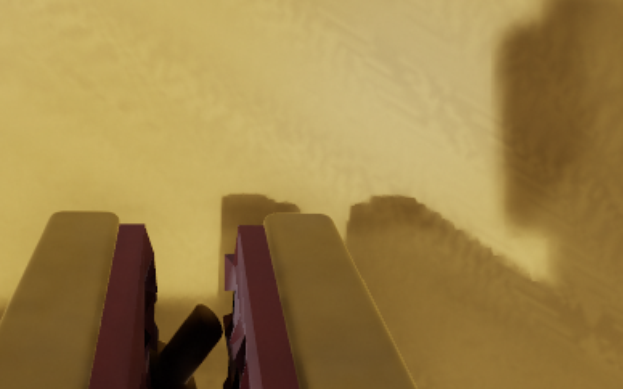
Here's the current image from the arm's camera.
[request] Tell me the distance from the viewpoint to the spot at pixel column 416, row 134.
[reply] 4.3 inches
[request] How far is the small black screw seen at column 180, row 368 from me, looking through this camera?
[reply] 2.8 inches
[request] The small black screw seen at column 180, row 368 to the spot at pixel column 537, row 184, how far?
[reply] 2.3 inches
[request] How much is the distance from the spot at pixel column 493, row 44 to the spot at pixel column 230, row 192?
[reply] 1.3 inches
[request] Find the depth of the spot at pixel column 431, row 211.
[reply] 4.4 inches
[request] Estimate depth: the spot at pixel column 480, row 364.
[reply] 4.7 inches
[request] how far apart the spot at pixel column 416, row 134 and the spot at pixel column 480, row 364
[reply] 1.2 inches
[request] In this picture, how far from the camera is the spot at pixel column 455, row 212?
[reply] 4.4 inches
